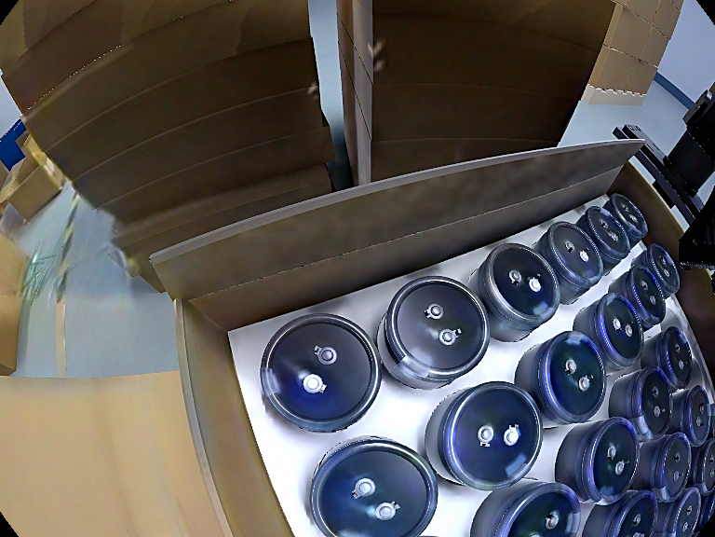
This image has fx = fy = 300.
### Quick one: the point at (x=267, y=65) or the point at (x=411, y=249), which is farther out from the camera?
the point at (x=267, y=65)

### How far off is the carton at pixel (x=222, y=141) from whoever took this picture (millimeters)?
415 mm

### What's the depth of the point at (x=302, y=119) in this frame (millimeters)?
433 mm

### Which has more distance from the camera: the brown cardboard box at pixel (x=218, y=446) or the point at (x=627, y=259)?
the point at (x=627, y=259)

### depth of the point at (x=654, y=400)
[millimeters]
81 mm

### In this image, is the point at (x=408, y=213) over 100 mm away from the camera?
nope

